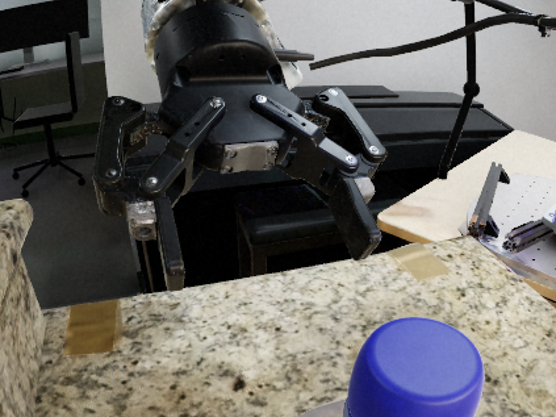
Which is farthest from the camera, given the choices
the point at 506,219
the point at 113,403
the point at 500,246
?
the point at 506,219

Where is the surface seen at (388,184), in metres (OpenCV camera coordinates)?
(0.402, -0.088, 1.516)

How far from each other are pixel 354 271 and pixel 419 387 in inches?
13.84

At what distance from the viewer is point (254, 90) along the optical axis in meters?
0.24

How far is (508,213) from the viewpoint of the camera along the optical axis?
0.70m

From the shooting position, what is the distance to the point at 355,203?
0.20 metres

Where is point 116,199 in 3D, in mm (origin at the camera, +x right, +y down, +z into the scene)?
(-73, -5, 184)

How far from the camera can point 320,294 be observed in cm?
39.0

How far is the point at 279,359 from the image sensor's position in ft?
1.03

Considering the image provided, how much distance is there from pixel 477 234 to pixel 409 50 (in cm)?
43.2

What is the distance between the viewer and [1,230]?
0.26 m

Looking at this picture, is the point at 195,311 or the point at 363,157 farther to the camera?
the point at 195,311

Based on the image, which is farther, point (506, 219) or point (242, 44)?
point (506, 219)

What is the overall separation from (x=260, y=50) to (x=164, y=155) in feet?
0.28

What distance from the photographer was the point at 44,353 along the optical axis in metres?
0.31

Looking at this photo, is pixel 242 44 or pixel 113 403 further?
pixel 113 403

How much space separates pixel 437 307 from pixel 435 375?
31.9 centimetres

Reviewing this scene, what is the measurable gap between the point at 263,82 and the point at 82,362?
0.25 meters

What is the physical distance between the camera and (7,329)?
0.24 meters

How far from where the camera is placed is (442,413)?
7.2 cm

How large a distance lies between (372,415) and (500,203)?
0.77 meters

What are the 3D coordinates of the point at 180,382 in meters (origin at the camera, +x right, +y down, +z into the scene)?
(-0.073, 0.128, 0.292)

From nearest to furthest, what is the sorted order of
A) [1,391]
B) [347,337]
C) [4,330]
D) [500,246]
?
[1,391] → [4,330] → [347,337] → [500,246]
